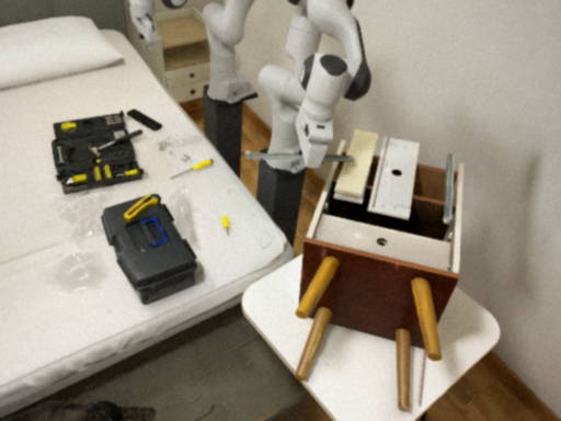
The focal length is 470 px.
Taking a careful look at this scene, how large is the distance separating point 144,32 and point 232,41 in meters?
0.349

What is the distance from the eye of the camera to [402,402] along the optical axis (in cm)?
120.5

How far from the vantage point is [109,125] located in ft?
6.877

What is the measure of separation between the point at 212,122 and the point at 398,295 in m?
1.378

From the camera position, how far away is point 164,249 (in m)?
1.490

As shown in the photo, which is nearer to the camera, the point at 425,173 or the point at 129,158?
the point at 425,173

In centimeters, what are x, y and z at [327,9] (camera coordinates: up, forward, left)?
(54.3, 127.0, -12.6)

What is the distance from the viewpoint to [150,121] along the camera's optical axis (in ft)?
7.065

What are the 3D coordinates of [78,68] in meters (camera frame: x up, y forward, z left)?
(0.718, 2.381, 1.023)

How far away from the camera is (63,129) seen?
2.043 meters

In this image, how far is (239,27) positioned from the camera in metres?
1.897

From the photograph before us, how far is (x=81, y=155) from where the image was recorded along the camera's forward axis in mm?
1941

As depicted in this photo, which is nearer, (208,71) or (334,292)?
(334,292)

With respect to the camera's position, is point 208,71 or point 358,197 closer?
point 358,197

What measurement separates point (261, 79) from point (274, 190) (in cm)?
45.6

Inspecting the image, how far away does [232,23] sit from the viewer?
6.178ft

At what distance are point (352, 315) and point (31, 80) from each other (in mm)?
1947
